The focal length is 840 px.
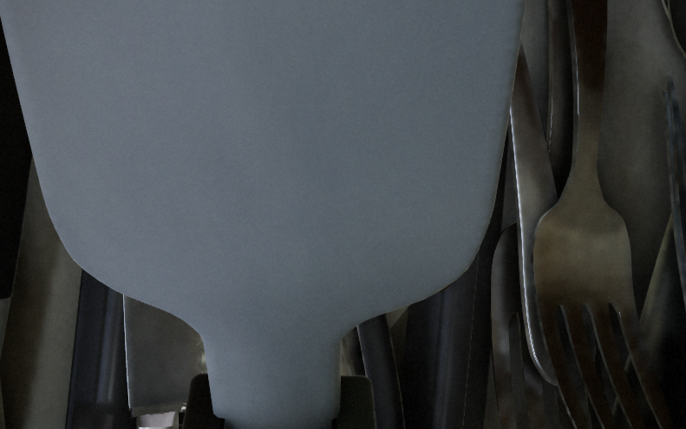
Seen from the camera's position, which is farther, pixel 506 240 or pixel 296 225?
pixel 506 240

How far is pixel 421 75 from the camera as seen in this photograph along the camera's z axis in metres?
0.093

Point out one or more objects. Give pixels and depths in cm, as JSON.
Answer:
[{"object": "fork", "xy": [601, 262], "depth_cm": 27.5}]

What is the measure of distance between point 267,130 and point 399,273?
2.8 cm

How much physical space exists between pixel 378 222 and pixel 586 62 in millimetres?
182

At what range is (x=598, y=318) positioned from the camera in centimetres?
27.1

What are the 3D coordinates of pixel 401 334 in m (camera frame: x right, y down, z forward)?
(0.019, 0.040, 0.280)

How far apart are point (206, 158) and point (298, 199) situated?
12 mm

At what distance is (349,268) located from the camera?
0.361 feet

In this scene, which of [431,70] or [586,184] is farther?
[586,184]

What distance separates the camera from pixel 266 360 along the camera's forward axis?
121 mm

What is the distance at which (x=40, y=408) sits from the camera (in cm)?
26.6

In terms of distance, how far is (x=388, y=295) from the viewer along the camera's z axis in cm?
11.4

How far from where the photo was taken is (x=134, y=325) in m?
0.254

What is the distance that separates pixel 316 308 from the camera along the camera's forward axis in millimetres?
115

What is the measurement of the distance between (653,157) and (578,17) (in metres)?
0.059

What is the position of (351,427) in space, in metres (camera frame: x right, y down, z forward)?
(0.001, 0.033, 0.131)

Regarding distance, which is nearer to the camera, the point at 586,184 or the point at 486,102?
the point at 486,102
